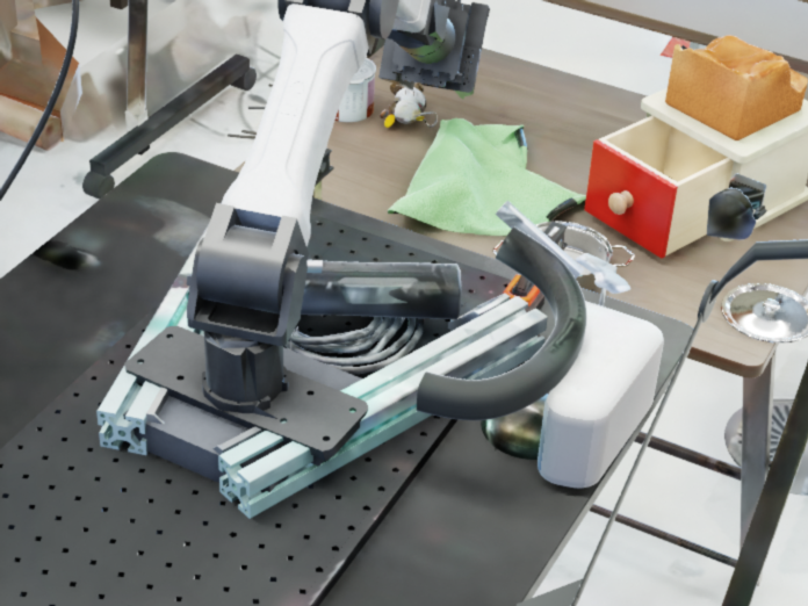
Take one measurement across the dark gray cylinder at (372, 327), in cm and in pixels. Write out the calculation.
Actual size ≈ 10.2 cm
Edge pixels: (371, 372), (374, 262)
Size in the image = sqrt((374 - 371)^2 + (372 - 262)^2) = 110 px
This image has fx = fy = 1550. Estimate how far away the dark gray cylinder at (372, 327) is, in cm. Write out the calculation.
Depth = focal length * actual size / size in the image = 1550 * 10.2 / 110 = 143.7 cm
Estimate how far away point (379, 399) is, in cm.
126.5
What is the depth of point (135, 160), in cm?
302.4
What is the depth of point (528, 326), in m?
1.356
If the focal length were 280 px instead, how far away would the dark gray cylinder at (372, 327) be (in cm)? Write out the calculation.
Depth = focal length * actual size / size in the image = 280 * 10.2 / 110 = 26.0 cm
